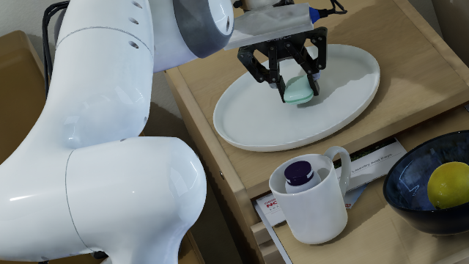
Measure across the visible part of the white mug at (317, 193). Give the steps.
Real size ≈ 12.3 cm
Edges: (304, 154), (332, 238)
Size in the image = √((332 − 304)² + (238 − 154)²) = 89 px
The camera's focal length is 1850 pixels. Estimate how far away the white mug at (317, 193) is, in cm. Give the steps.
Depth = focal length × real size ÷ size in the image = 1850 × 12.3 ÷ 89 = 255.7 cm
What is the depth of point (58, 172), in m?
1.904
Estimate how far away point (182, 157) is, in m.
1.886
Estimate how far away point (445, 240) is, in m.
2.451
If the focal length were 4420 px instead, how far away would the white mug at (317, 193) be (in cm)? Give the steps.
Depth = focal length × real size ÷ size in the image = 4420 × 12.3 ÷ 89 = 610.9 cm
